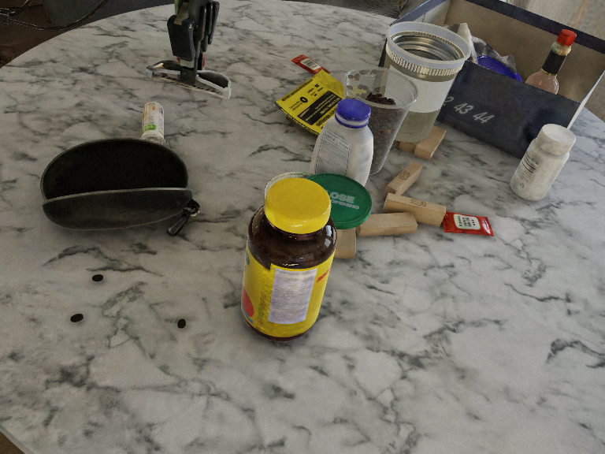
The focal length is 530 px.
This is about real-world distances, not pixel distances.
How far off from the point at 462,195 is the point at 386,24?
539mm

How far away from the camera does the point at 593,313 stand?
61.4 cm

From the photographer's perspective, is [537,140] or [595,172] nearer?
[537,140]

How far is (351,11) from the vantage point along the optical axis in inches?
44.70

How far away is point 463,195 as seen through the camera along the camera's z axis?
738mm

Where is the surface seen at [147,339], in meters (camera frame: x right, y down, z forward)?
(-0.149, 0.108, 0.512)

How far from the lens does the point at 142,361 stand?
0.49 metres

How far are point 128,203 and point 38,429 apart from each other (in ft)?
0.75

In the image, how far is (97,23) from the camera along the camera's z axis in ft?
3.10

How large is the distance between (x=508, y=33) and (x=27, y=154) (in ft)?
2.76

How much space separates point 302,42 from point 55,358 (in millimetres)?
733

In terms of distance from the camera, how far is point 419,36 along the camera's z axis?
29.78 inches

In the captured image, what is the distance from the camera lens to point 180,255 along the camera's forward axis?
591mm

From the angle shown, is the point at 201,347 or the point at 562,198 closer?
the point at 201,347

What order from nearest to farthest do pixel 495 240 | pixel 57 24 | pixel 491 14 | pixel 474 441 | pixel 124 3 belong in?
pixel 474 441, pixel 495 240, pixel 491 14, pixel 57 24, pixel 124 3

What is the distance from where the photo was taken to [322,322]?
0.55 meters

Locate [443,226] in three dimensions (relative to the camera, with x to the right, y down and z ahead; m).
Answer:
(0.182, -0.001, 0.686)
